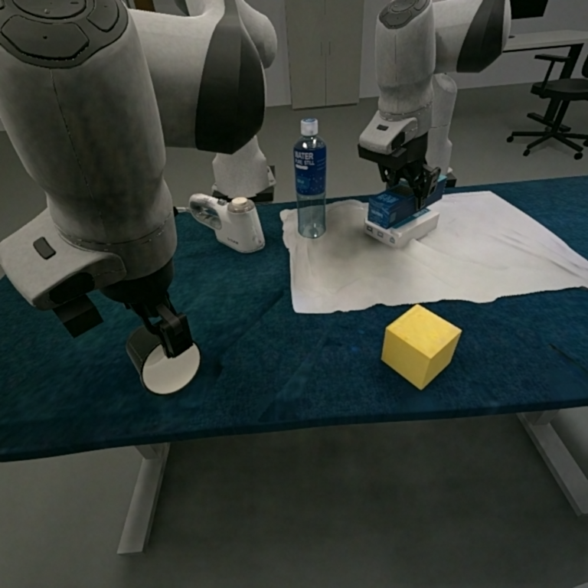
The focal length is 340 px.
Which of the yellow cube at pixel (x=427, y=341) and the white cloth at pixel (x=492, y=231) is at the front, depth-wise?

The yellow cube

How far does the camera sit from the clear plastic bottle at pixel (x=309, y=227)? Say it as you would aloud.

Twenty-nine inches

From the camera's viewpoint, is the spot at pixel (x=168, y=75) closer in than the white handheld steamer at pixel (x=246, y=232)?

Yes

